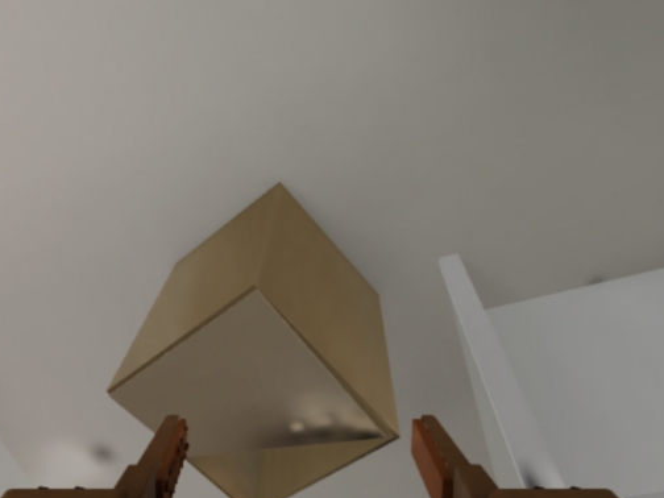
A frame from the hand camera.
If you measured straight from the surface at <339, 419> to the cardboard box at <219, 336> with a ruler, what would you get? A rough figure will do.
Answer:
about 7 inches
For this image, determine the depth of the surface at <319, 474>. A rough figure will do.
Answer:
about 29 inches
Given the surface at <266, 235> and the surface at <193, 253>, return the one farther from the camera.
Answer:
the surface at <193, 253>
